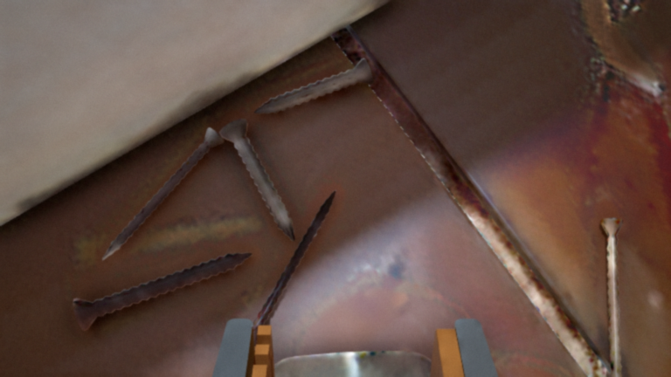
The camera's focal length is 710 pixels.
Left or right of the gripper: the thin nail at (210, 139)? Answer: To bring the tool in line with the thin nail at (210, 139), nudge it left.
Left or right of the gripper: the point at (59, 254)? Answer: To bring the tool in line with the point at (59, 254), nudge it left.
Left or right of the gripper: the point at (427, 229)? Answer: To bring the tool in line with the point at (427, 229), nudge it right.
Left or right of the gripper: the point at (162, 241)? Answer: To bring the tool in line with the point at (162, 241), nudge it left.
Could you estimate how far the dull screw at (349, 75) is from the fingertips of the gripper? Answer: From the end effector fingertips to the dull screw at (349, 75) it is 0.065 m.
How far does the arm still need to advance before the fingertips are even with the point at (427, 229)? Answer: Along the tool axis, the point at (427, 229) sits beyond the tool tip by 0.038 m.
